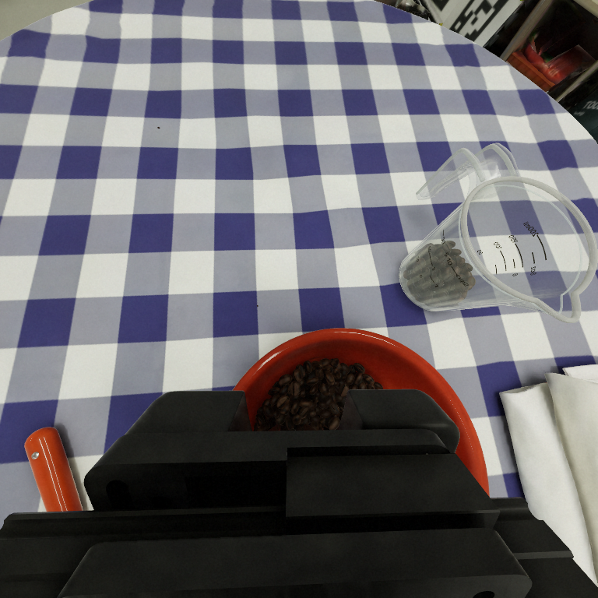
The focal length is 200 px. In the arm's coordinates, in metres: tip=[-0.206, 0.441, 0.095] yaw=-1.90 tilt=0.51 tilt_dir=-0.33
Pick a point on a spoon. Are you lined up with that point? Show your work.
Spoon: pixel (46, 445)
Going straight down, the gripper lands at: (291, 424)
Error right in the picture ≈ -0.180 m
Error up in the picture ≈ -0.013 m
Picture right, in the arm's axes = (cos(yaw), sin(yaw)) = (cos(-1.90), sin(-1.90)) = (-0.323, -0.946)
Picture up, in the arm's axes = (-sin(yaw), cos(yaw)) = (0.946, -0.323)
Move = error right × picture right + error up × picture up = -0.180 × (-0.323, -0.946) + (-0.013) × (0.946, -0.323) = (0.046, 0.174) m
New position = tip + move = (-0.206, 0.441) + (0.046, 0.174) = (-0.160, 0.615) m
Distance to move = √(0.046² + 0.174²) = 0.180 m
Lined up (within 0.02 m)? 0.180 ≥ 0.02, so no
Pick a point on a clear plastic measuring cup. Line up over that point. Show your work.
Clear plastic measuring cup: pixel (530, 233)
Going straight down, the gripper lands at: (291, 424)
Error right in the picture ≈ 0.174 m
Error up in the picture ≈ 0.139 m
Picture right, in the arm's axes = (cos(yaw), sin(yaw)) = (cos(-1.90), sin(-1.90)) = (-0.323, -0.946)
Picture up, in the arm's axes = (-sin(yaw), cos(yaw)) = (0.946, -0.323)
Move = error right × picture right + error up × picture up = 0.174 × (-0.323, -0.946) + 0.139 × (0.946, -0.323) = (0.075, -0.210) m
New position = tip + move = (-0.206, 0.441) + (0.075, -0.210) = (-0.131, 0.231) m
Distance to move = √(0.075² + (-0.210)²) = 0.223 m
Lined up already (within 0.02 m)? 0.223 ≥ 0.02, so no
